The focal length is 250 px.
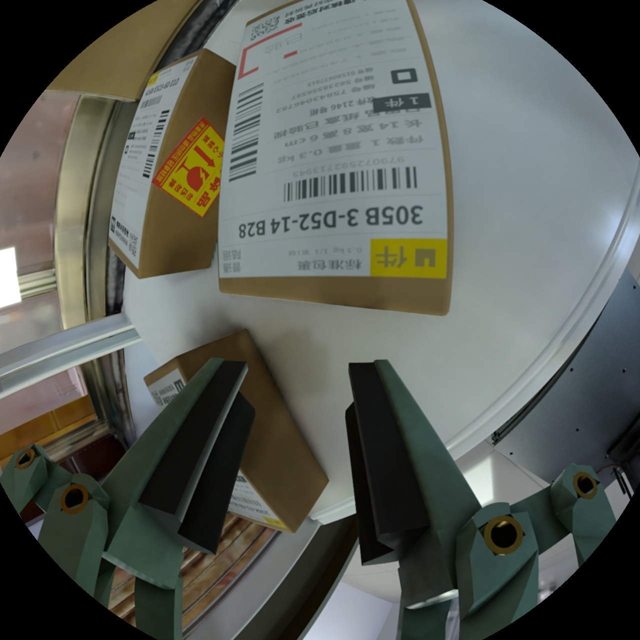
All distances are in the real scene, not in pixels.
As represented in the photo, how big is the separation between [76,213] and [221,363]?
430 mm

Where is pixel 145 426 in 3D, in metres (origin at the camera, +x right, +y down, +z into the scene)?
(-0.504, 0.309, 0.545)

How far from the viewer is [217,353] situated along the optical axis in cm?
14.5

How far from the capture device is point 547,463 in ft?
1.214

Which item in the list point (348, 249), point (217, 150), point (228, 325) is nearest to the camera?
point (348, 249)

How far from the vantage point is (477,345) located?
0.359 feet

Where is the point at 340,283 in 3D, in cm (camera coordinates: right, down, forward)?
(0.6, -1.0, 6.8)

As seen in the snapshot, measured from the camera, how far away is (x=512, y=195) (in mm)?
83

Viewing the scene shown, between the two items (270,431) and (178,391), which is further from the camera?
(270,431)

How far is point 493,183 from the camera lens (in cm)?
8.6

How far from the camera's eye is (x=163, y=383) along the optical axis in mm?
138

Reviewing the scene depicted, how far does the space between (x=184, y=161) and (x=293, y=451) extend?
20.5 centimetres

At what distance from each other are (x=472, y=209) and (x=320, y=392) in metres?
0.141

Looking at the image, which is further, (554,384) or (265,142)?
(554,384)

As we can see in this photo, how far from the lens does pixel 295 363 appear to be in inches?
6.48

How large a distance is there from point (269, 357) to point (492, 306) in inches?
5.74

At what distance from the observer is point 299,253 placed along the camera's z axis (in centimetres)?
7.1
